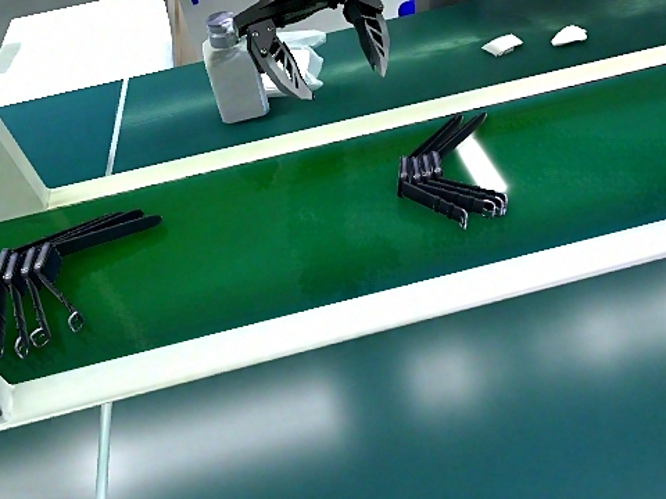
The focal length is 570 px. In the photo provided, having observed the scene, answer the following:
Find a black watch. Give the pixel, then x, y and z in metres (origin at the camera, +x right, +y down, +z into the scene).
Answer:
(46, 264), at (-0.314, 0.016, 0.620)

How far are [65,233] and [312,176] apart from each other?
0.301m

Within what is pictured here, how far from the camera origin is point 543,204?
0.636 metres

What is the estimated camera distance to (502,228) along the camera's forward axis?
0.619 meters

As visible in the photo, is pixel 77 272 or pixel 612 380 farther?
pixel 77 272

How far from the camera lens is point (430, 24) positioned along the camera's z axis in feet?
3.050

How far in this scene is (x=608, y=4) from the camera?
35.62 inches

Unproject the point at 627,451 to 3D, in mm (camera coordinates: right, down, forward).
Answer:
(232, 159, 447)

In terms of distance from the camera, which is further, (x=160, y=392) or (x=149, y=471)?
(x=160, y=392)

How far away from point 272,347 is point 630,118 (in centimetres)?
53.4

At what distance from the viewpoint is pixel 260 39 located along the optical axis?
0.540m

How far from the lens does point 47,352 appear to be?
0.579m

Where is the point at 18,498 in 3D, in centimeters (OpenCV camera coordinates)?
(-26.6, 21.0, 47.9)

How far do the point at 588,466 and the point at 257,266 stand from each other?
0.368 m

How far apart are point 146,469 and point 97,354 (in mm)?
143

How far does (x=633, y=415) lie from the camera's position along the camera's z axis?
46.5cm

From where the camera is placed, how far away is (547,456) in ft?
1.479

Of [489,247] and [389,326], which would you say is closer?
[389,326]
